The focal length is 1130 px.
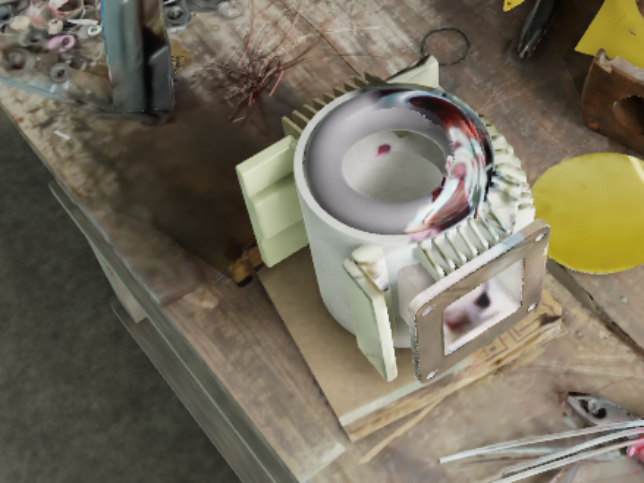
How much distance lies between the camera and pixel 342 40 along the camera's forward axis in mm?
1402

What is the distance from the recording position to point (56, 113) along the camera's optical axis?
138.5 centimetres

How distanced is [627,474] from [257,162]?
46.0 centimetres

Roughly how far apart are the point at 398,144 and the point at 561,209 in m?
0.23

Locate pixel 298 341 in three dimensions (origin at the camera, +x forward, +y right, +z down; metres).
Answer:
(1.173, -0.024, 0.104)

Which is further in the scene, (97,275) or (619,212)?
(97,275)

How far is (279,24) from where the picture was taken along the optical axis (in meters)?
1.43

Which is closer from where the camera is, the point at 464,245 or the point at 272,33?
the point at 464,245

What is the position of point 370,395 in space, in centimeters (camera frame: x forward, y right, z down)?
(113.0, 4.9, 15.5)

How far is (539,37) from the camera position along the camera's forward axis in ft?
4.43

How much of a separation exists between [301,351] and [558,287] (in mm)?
279

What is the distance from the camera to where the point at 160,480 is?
2.15 metres

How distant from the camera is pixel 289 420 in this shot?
1131 millimetres

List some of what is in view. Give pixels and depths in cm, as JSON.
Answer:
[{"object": "finned green motor stator", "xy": [464, 226], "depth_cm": 99.1}]

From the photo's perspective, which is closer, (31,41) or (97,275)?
(31,41)

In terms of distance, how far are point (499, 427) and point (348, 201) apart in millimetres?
286

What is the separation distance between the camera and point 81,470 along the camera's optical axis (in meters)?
2.18

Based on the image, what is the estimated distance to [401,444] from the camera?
1.10 m
